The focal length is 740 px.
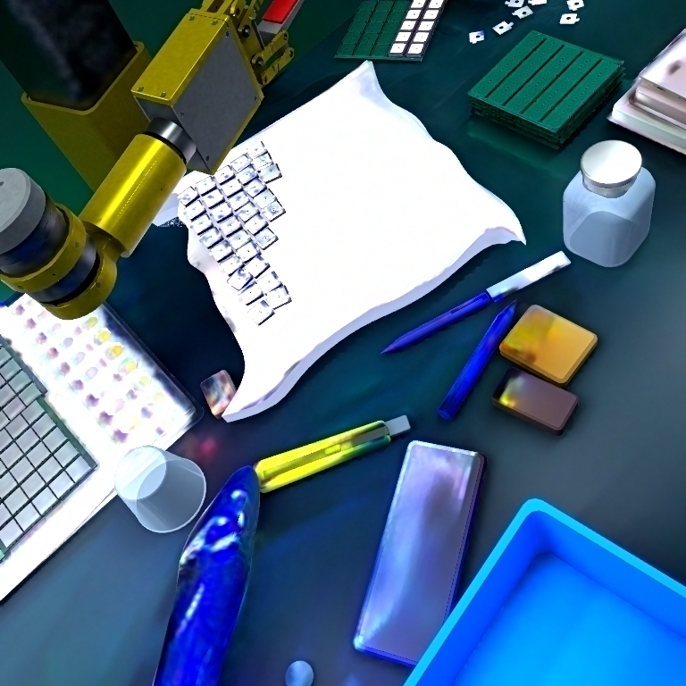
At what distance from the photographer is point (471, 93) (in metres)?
0.83

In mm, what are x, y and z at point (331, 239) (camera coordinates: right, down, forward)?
(-12, -107, 772)

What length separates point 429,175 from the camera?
78.1 cm

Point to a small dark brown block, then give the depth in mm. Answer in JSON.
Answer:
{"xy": [539, 406], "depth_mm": 641}

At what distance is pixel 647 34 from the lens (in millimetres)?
853

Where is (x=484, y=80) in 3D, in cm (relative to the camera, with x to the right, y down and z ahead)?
(15.9, -29.5, 83.4)

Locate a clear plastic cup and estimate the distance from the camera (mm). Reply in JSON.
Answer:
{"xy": [158, 475], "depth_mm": 652}

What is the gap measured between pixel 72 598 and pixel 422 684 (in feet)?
1.14

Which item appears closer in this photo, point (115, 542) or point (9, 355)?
point (115, 542)

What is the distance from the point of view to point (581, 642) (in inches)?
21.82

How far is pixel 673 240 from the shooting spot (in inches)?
27.92

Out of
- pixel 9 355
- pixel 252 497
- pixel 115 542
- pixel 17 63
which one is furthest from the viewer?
pixel 17 63

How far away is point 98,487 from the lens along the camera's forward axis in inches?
28.51

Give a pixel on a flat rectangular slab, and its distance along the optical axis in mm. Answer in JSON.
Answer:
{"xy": [421, 575], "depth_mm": 602}

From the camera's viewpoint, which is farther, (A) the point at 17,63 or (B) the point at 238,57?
(A) the point at 17,63

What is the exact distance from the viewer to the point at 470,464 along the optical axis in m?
0.64

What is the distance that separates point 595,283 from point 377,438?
25.6 centimetres

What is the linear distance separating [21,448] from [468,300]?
479 millimetres

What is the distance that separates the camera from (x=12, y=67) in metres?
0.97

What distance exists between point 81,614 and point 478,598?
1.204 ft
